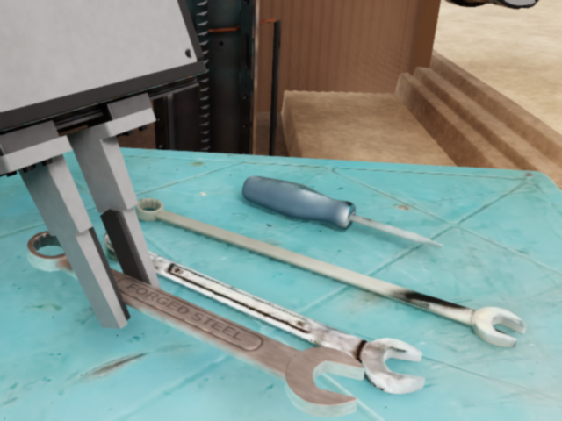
> How far does the camera sit from the blue handled screwdriver @ (310, 203)? Report lengths in mm.
388 millimeters.
> How far does the camera sit from the silver wrench @ (485, 318)? Report lengths in mm.
299 millimeters.
> How far does the camera sit from the point at (126, 252)? Report lengths in mm.
243 millimeters.
> How far does the camera sit from the point at (75, 109)? Report lengths in mm.
207 millimeters.
> How far does the camera sit from the brownish combination wrench @ (306, 396)? Report lengths in mm.
186 millimeters.
> How far does the camera sit from the point at (82, 283)? Report lengths in mm.
232 millimeters.
